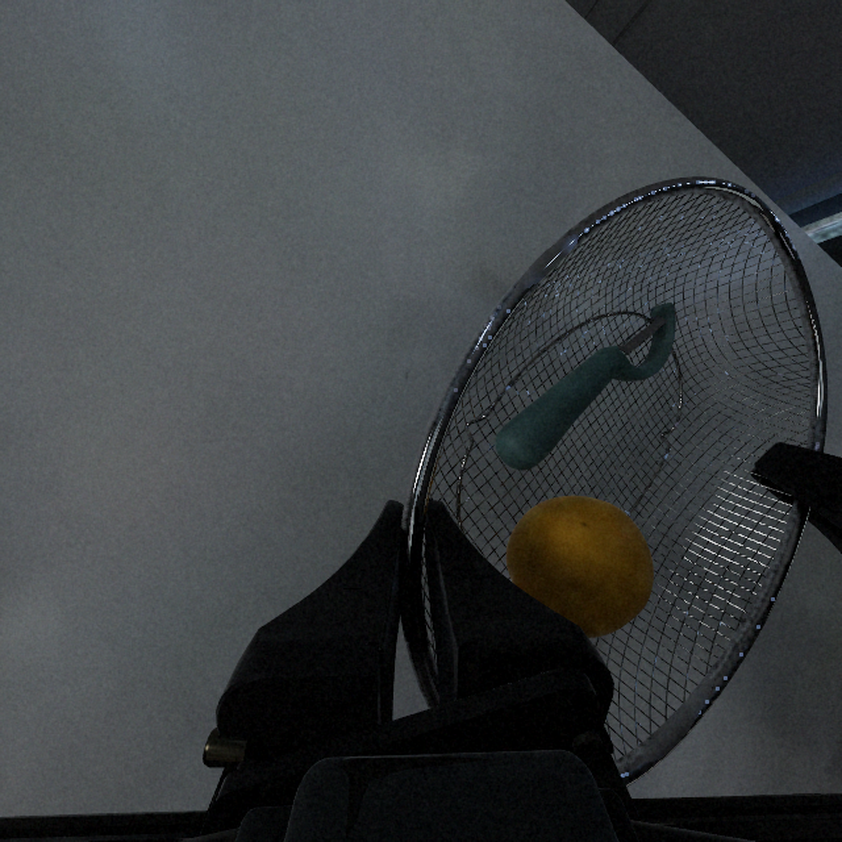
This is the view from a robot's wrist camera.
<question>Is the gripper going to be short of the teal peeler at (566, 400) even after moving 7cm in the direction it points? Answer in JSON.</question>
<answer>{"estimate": false}</answer>
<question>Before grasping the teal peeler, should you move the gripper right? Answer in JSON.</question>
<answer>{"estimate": true}</answer>
